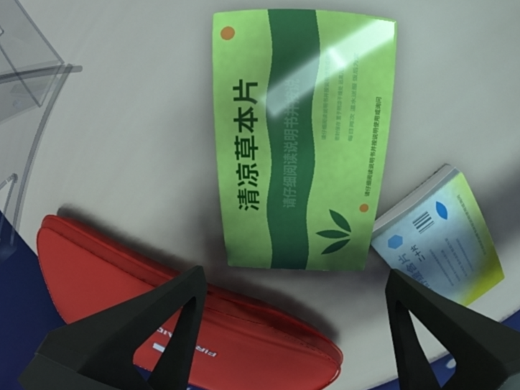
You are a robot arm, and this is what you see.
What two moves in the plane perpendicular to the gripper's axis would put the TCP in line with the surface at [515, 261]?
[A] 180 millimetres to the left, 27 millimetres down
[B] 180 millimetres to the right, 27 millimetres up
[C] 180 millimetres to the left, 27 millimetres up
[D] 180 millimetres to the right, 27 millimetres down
D
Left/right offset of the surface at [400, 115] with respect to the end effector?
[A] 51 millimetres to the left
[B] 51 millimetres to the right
B
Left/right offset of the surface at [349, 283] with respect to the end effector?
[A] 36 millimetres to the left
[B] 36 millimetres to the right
B
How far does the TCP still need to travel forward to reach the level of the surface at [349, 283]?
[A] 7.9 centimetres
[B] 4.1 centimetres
B
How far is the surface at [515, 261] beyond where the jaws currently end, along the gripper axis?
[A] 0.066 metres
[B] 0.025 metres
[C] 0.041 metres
C
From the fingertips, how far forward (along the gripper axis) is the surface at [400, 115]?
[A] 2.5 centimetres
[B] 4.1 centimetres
B
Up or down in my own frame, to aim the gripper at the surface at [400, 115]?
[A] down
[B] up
B
